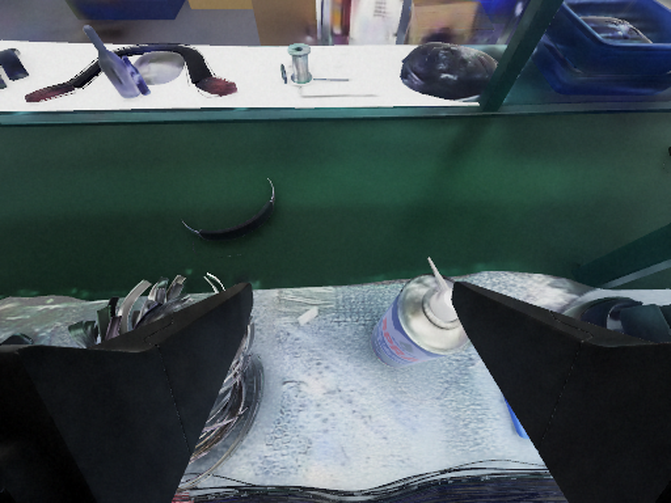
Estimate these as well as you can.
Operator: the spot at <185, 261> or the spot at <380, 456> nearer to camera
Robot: the spot at <380, 456>
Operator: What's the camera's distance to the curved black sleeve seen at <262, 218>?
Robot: about 442 millimetres
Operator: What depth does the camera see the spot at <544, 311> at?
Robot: about 75 millimetres
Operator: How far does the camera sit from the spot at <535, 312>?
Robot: about 74 millimetres
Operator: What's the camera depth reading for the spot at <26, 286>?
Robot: about 394 millimetres
